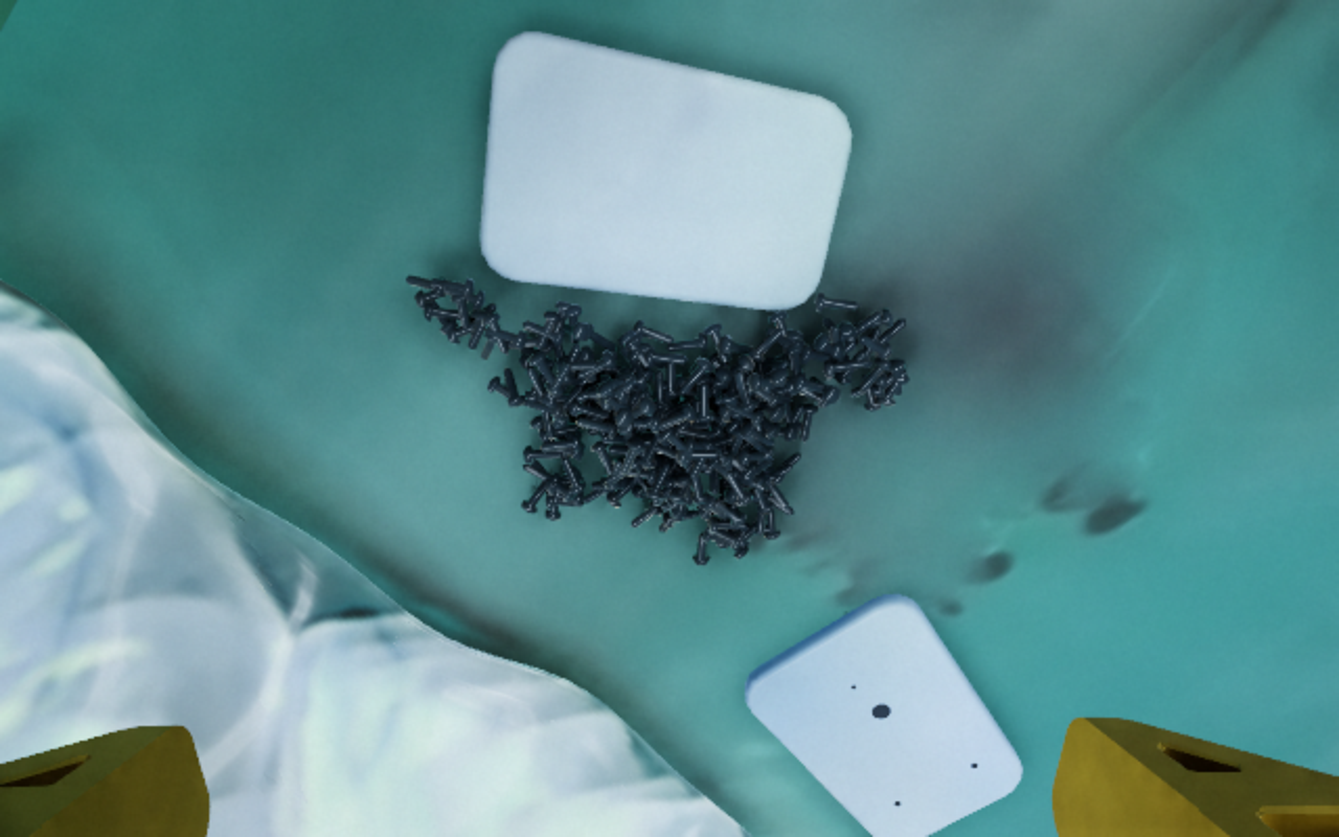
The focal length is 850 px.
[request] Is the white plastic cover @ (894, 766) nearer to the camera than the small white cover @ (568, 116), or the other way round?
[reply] The small white cover.
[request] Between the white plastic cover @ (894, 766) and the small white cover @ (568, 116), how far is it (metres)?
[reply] 0.175 m.
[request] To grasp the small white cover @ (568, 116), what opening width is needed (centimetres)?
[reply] 4.4 cm.
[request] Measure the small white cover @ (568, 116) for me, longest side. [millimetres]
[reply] 68 mm.
